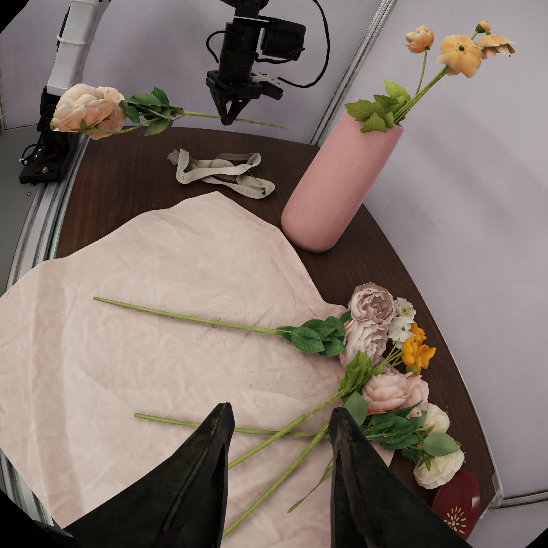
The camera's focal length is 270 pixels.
Operator: The peach peony spray at pixel (79, 101) vs the peach poppy spray at pixel (384, 107): is the first one nearer the camera? Write 1 for yes and 0 for no.
Robot: 1
Operator: Can you tell how far the orange poppy spray at pixel (361, 364) is from the camera? Give it in centimeters. Digits only.
Robot: 34.0
Operator: From the camera, how far is the pink vase at pixel (328, 187)? Give it in centimeters. Digits only.
Robot: 40.0
Operator: I want to know how far the pale pink peony spray at pixel (367, 335) is from the camera. Give it in centimeters. Digits only.
Robot: 35.8
Operator: Give me the range from the camera to the white peony spray at pixel (410, 434). Give it in centimeters. Digits only.
Robot: 29.8
Operator: Give me the depth of point (34, 222). Give it in centimeters. Digits only.
Robot: 33.2
